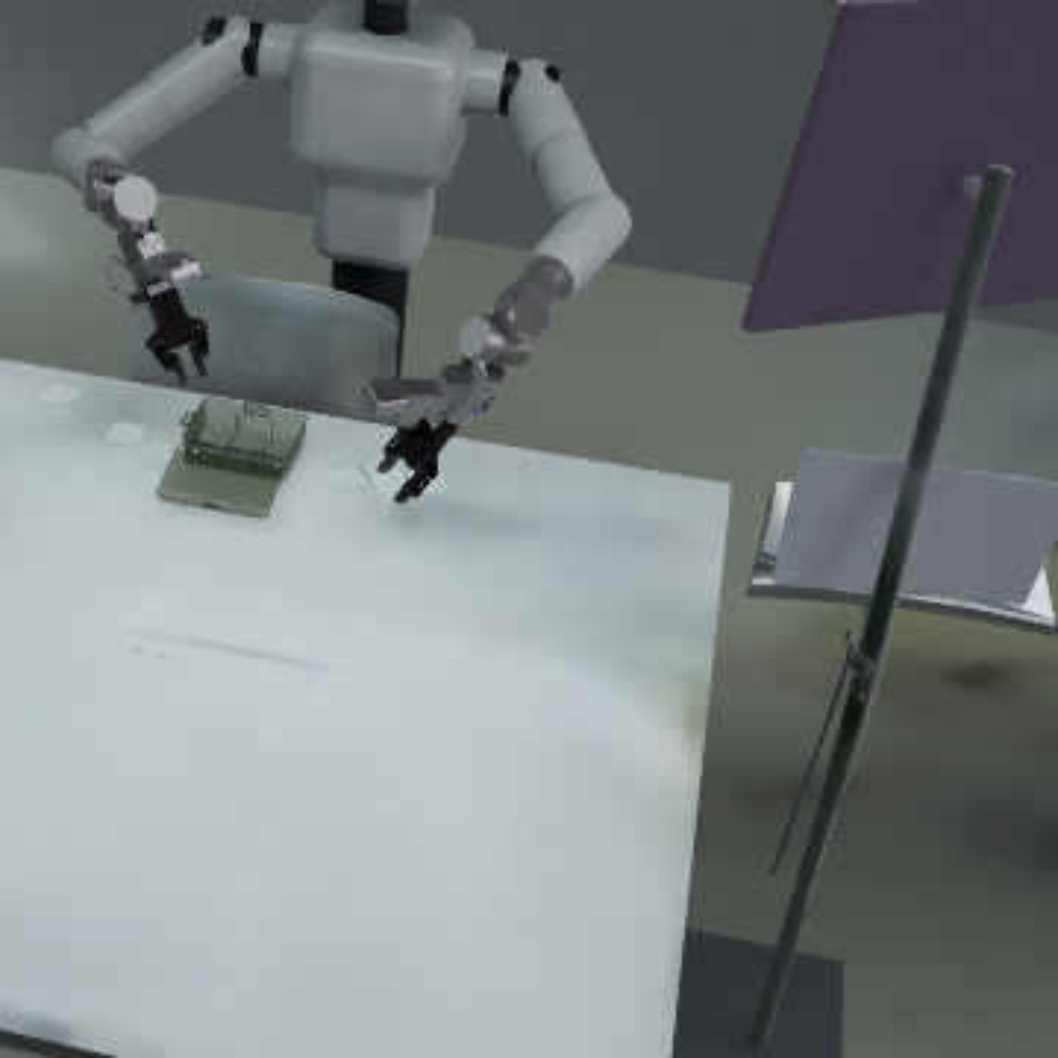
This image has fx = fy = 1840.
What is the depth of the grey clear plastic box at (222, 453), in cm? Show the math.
Real span ≈ 17.0 cm
Opposite edges: (176, 444), (290, 467)
Span in pixels = √((290 - 176)² + (467 - 444)²) = 116 px
Distance = focal length · real span / span in pixels = 1840 · 17.0 / 116 = 269.7 cm
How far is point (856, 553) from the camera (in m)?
2.302
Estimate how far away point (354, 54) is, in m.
2.748
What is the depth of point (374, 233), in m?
2.927
